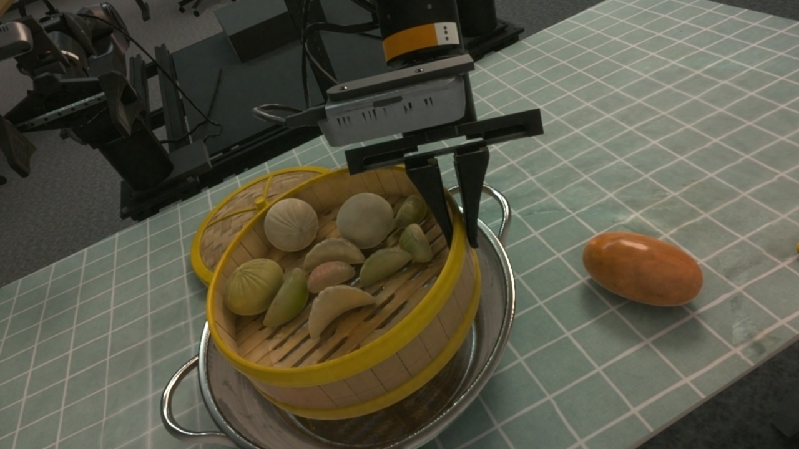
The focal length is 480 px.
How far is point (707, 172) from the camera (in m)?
0.51
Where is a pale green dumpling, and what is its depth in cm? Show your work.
Pixel: (407, 216)
Edge pixels: (401, 228), (421, 198)
Size in pixels = √((421 − 401)² + (228 − 198)²) = 36 px
Actual size ≈ 3.3 cm
Distance from the camera = focal length × actual size ÷ size in pixels = 480 × 3.3 ÷ 36 = 44.0 cm
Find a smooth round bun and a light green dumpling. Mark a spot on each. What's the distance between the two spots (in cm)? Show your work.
Smooth round bun: at (369, 226), depth ≈ 39.6 cm
Light green dumpling: at (416, 243), depth ≈ 38.6 cm
Offset across the image ≈ 4.1 cm
Depth offset = 39.6 − 38.6 = 1.0 cm
Total distance = √(offset across the image² + depth offset²) = √(4.1² + 1.0²) = 4.2 cm
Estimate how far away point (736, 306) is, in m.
0.40
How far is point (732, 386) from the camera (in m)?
1.05
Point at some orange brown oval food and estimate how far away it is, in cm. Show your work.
Pixel: (658, 271)
Edge pixels: (633, 299), (652, 237)
Size in pixels = √((652 − 633)² + (299 − 237)²) = 65 px
Actual size ≈ 5.4 cm
Distance from the camera = focal length × actual size ÷ size in pixels = 480 × 5.4 ÷ 65 = 39.9 cm
